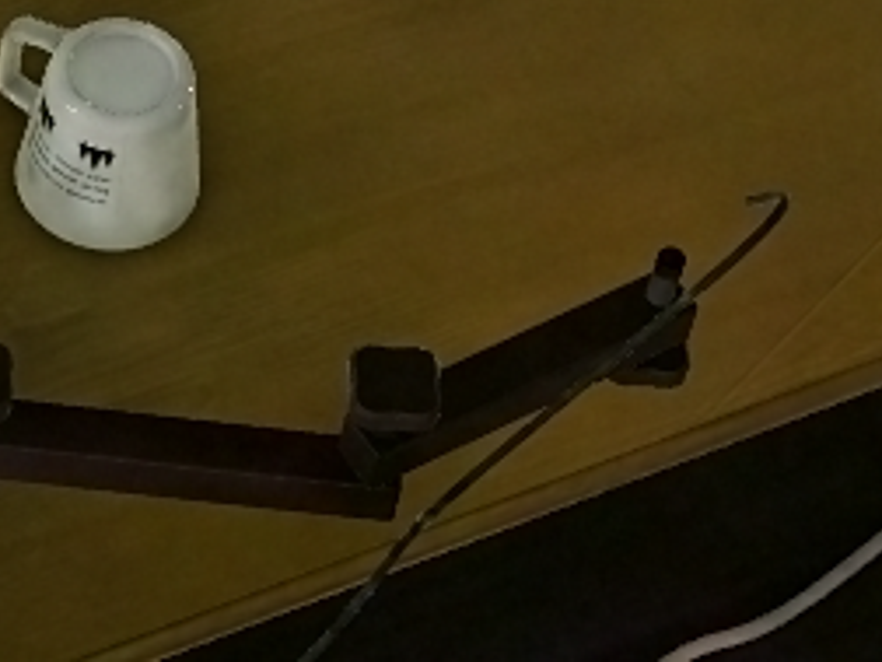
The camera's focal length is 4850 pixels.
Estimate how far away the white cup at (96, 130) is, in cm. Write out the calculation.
Real span: about 11.7 cm
Edges: (96, 21), (96, 247)
Span in pixels = 247 - 21 = 226 px
Depth = focal length * real span / span in pixels = 4850 * 11.7 / 226 = 251.1 cm
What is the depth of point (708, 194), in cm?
256.1
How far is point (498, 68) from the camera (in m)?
2.60
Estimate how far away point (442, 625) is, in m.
3.26
